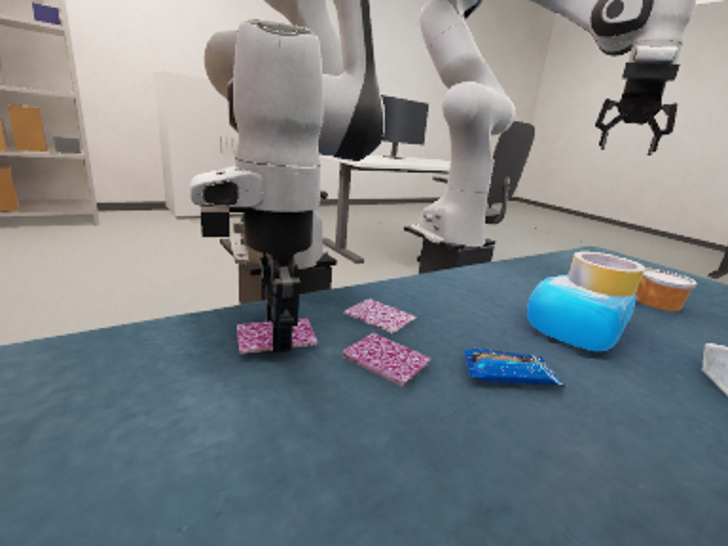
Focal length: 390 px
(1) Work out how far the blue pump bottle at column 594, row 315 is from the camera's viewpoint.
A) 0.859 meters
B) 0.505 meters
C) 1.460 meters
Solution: B
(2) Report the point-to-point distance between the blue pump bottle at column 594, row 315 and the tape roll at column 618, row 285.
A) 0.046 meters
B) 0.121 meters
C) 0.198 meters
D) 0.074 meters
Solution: D
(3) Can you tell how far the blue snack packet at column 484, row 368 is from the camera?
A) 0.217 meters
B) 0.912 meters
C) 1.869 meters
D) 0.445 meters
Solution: D
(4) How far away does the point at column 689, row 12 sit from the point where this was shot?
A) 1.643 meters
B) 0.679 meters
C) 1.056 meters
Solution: B
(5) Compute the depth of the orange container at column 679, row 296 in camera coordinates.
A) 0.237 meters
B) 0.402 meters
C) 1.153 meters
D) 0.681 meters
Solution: D
